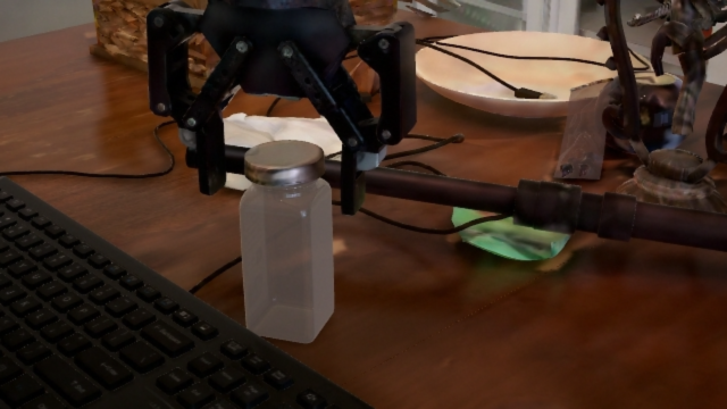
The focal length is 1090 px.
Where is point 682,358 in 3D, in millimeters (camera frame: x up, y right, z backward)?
(-86, 178, -611)

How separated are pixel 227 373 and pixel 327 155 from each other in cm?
36.1

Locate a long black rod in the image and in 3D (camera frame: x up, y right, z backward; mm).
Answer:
(671,227), at (-15, 193, -685)

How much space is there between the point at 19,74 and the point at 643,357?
73.3 centimetres

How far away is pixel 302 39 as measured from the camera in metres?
0.56

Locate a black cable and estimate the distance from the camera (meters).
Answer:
(460, 227), 0.714 meters

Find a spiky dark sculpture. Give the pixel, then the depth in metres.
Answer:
(686,185), 0.768 metres

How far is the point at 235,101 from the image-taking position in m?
1.02

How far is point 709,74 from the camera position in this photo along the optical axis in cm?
232.1

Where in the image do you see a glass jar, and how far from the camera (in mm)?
[275, 253], 607 mm

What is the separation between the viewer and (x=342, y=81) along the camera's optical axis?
58.3cm

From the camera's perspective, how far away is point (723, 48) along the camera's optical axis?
0.72 meters

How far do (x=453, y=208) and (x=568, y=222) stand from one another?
0.353ft

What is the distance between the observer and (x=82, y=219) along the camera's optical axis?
2.571 feet

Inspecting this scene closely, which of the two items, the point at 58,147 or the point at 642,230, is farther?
the point at 58,147

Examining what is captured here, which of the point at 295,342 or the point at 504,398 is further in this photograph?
the point at 295,342

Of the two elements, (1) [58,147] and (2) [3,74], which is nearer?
(1) [58,147]

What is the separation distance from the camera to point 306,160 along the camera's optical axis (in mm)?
595

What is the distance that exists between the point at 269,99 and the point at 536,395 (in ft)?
1.71

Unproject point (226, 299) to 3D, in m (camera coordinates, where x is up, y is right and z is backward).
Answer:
(-0.059, -0.085, -0.676)

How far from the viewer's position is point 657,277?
0.70m
